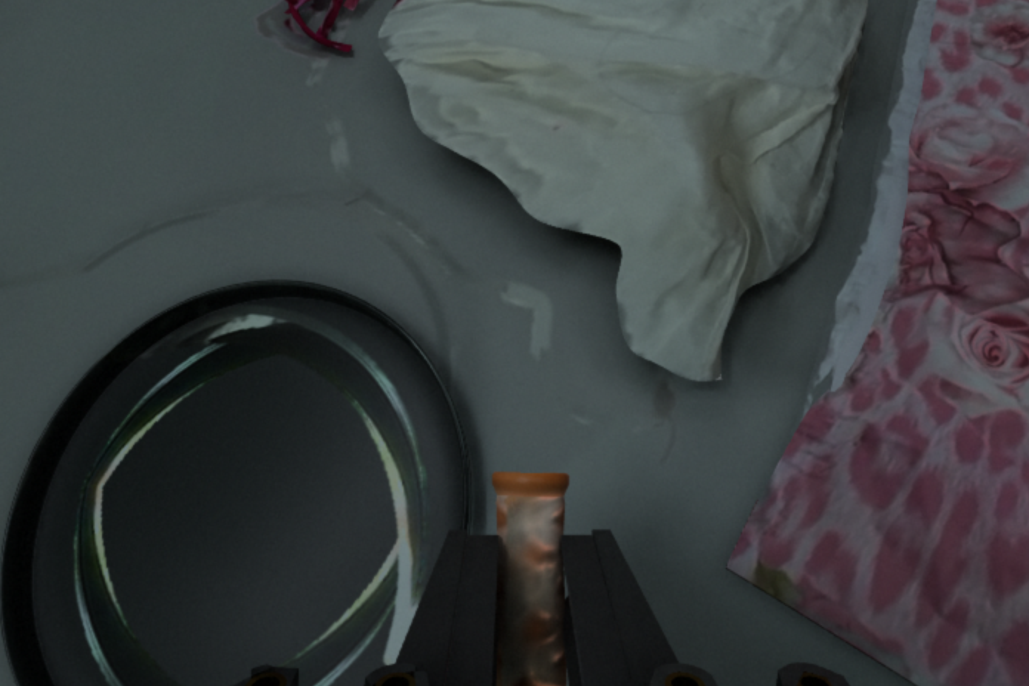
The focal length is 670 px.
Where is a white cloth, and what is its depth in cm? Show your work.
Position in the image: (558, 31)
Endpoints: (378, 43), (841, 137)
Size in the image = sqrt((841 - 378)^2 + (137 - 43)^2) = 472 px
Actual size ≈ 21.4 cm
Distance from the camera = focal length * actual size / size in the image = 670 * 21.4 / 472 = 30.4 cm
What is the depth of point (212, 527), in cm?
27.4
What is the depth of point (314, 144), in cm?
34.6
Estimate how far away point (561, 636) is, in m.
0.156
